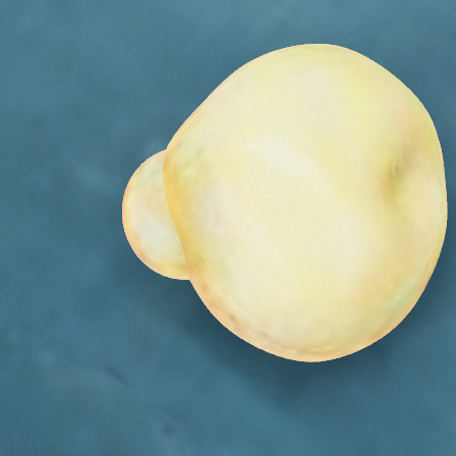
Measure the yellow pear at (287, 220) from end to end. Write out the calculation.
True span ≈ 7.1 cm
Edge pixels: (214, 316), (398, 79)
Span in the image = √((398 − 214)² + (316 − 79)²) = 300 px
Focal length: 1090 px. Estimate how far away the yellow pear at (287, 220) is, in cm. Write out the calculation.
Depth = focal length × true span / span in the image = 1090 × 7.1 / 300 = 25.8 cm
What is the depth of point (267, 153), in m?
0.240
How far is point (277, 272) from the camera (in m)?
0.240
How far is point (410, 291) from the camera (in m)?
0.254
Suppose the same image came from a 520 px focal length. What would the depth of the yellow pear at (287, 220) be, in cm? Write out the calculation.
Depth = focal length × true span / span in the image = 520 × 7.1 / 300 = 12.3 cm
